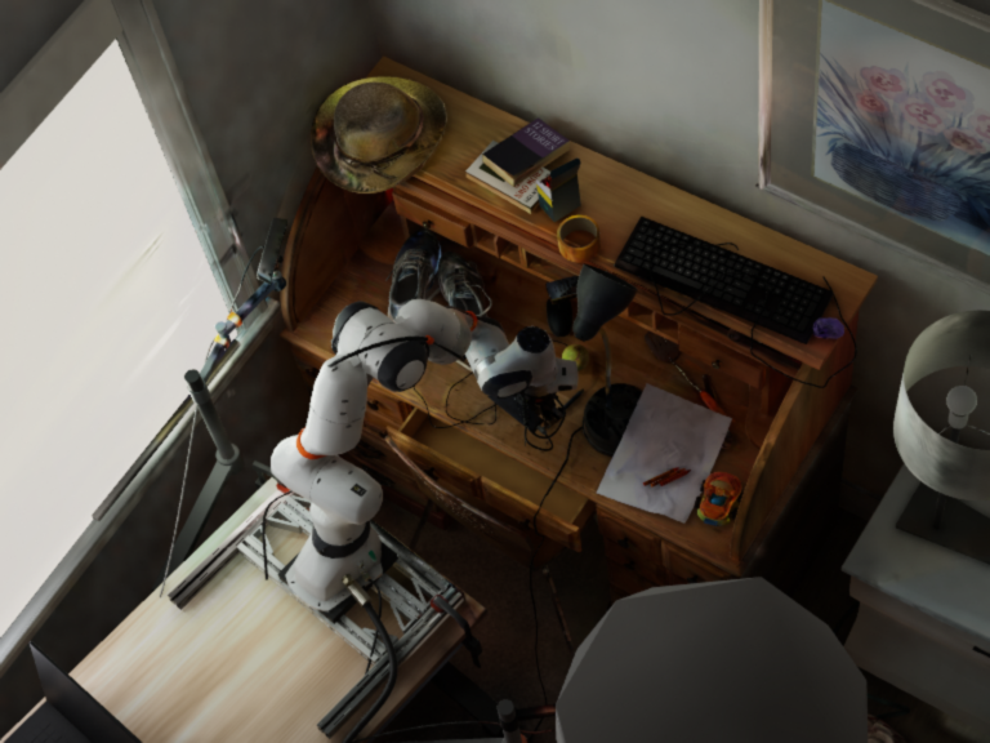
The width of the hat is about 0.30 m.
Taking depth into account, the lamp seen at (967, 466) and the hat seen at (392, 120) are 1.44 m apart.
